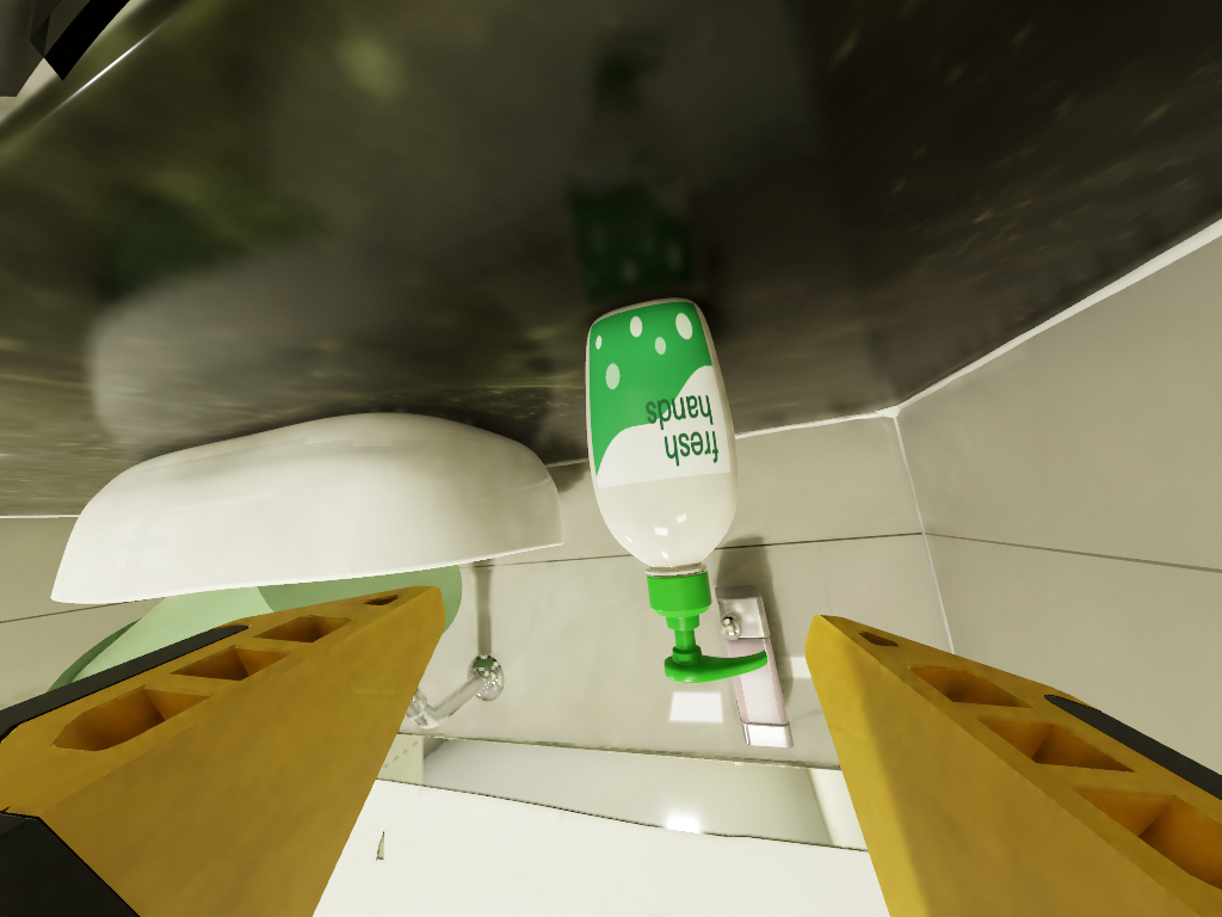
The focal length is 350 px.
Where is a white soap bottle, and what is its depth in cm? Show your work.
Position in the image: (661, 498)
Opposite edges: (637, 303), (683, 576)
Apparent size = sqrt((683 - 637)^2 + (576 - 303)^2) = 277 px
Real size ≈ 12.9 cm
Depth = focal length * real size / apparent size = 350 * 12.9 / 277 = 16.3 cm
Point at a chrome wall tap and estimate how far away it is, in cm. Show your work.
Position in the image: (483, 679)
Opposite edges: (409, 717), (502, 669)
Apparent size = sqrt((502 - 409)^2 + (717 - 669)^2) = 105 px
Real size ≈ 15.4 cm
Depth = focal length * real size / apparent size = 350 * 15.4 / 105 = 51.3 cm
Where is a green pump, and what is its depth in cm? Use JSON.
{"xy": [680, 608], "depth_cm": 15.2}
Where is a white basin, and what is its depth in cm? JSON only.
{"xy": [211, 500], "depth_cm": 24.9}
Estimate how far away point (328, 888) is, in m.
0.611
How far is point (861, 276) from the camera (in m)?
0.172
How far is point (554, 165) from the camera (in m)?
0.104
